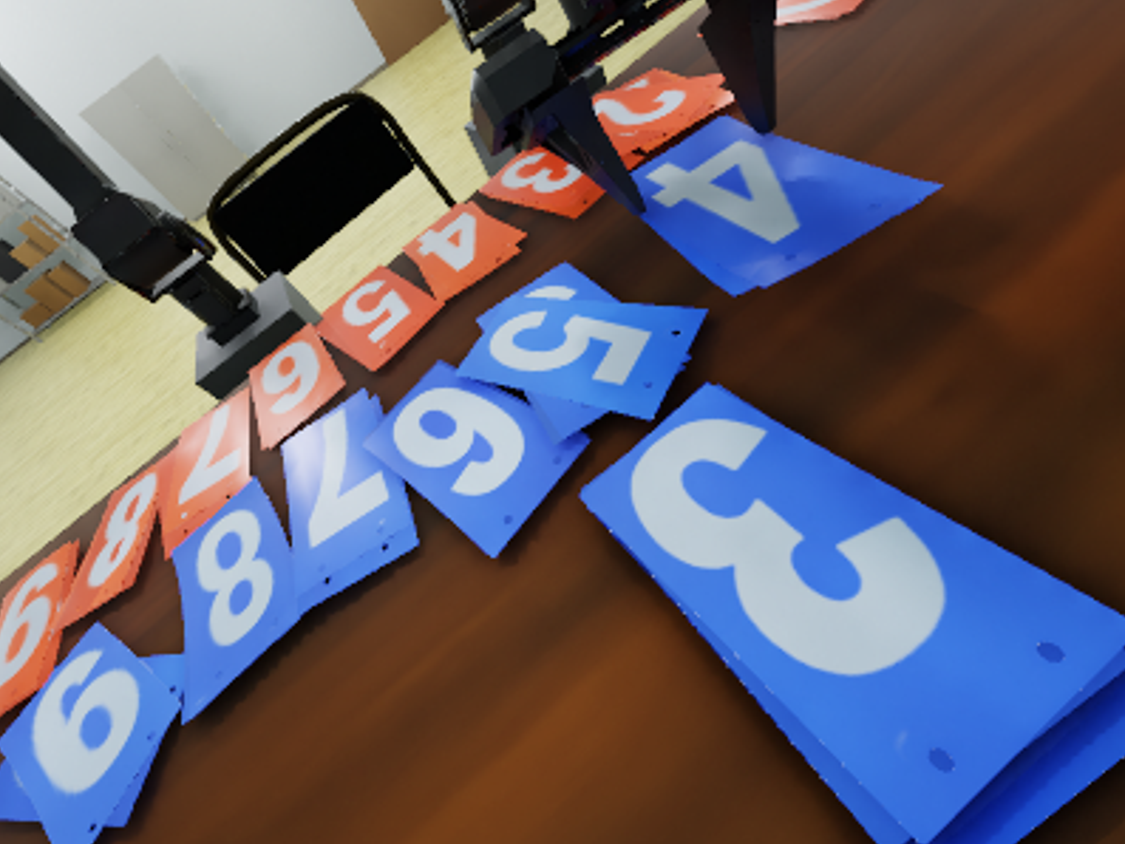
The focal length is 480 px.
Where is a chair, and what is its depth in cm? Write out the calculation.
Pixel: (284, 199)
Opposite edges: (232, 259), (410, 140)
Size in pixels = √((410 − 232)² + (259 − 140)²) = 214 px
Actual size ≈ 43.5 cm
Distance from the camera = focal length × actual size ÷ size in pixels = 480 × 43.5 ÷ 214 = 97.6 cm
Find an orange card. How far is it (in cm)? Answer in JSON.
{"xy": [636, 106], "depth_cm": 43.8}
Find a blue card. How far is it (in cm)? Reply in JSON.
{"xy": [865, 613], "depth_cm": 14.8}
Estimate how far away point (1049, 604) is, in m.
0.131
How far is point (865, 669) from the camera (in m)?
0.141
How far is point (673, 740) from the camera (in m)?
0.164
